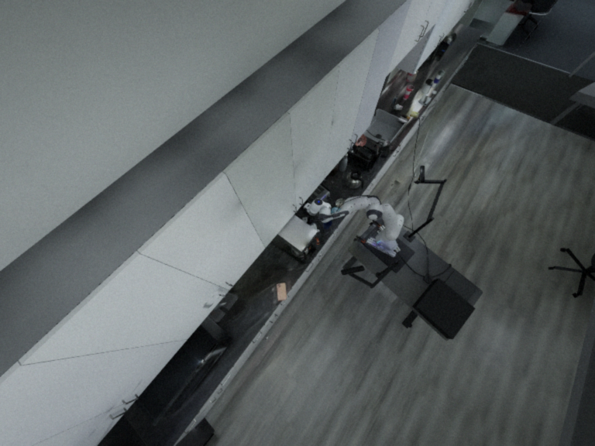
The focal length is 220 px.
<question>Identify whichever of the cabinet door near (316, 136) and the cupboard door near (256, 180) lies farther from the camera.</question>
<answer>The cabinet door</answer>
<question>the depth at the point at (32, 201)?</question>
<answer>687mm</answer>
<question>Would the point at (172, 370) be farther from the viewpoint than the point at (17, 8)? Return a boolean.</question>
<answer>True</answer>
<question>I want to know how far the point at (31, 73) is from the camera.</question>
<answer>549mm</answer>
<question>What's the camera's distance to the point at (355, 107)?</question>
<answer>1595mm</answer>
